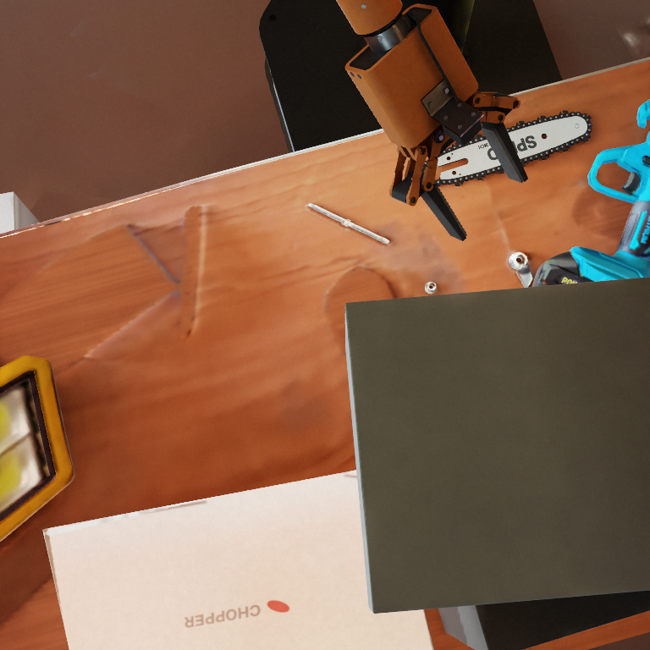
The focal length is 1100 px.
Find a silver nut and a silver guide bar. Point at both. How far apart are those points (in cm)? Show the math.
Silver nut: at (522, 272), depth ≈ 115.9 cm
Silver guide bar: at (564, 131), depth ≈ 119.4 cm
Gap in the image plane ≈ 16.4 cm
Depth gap = 119.4 - 115.9 = 3.5 cm
Total distance = √(gap in the image plane² + depth gap²) = √(16.4² + 3.5²) = 16.8 cm
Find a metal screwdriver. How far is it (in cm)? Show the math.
Location: (337, 217)
Opposite edges: (308, 203), (388, 243)
Apparent span = √((388 - 308)² + (243 - 203)²) = 89 px
True span ≈ 9.6 cm
Distance = focal length · true span / apparent span = 1100 · 9.6 / 89 = 118.7 cm
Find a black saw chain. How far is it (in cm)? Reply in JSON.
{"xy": [564, 147], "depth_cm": 119.0}
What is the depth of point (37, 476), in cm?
108.4
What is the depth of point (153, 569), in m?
0.91
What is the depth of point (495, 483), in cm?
66.1
